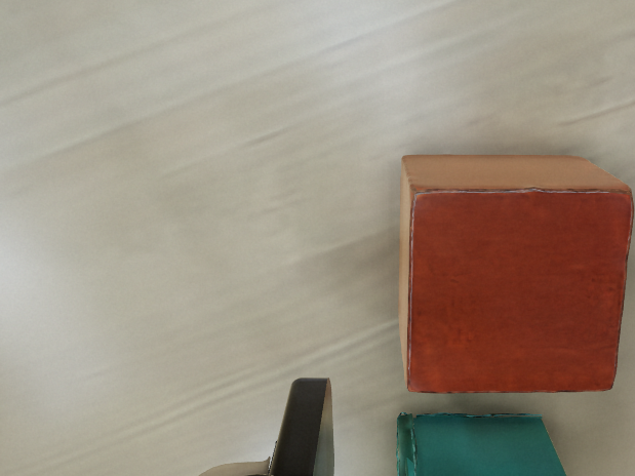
[request] Sideways and up-down adjustment to point the claw at the red-orange block at pixel (555,258), in cm?
[reply] right 0.6; up 2.1
[request] State the gripper-frame displacement from the fingertips to the spot at pixel (469,38). I need it in cm.
[reply] left 0.9; up 6.7; forward 7.4
[request] Is the red-orange block at pixel (555,258) beyond where the jaws end up after a 1 centimetre advance along their pointing direction?
[reply] yep
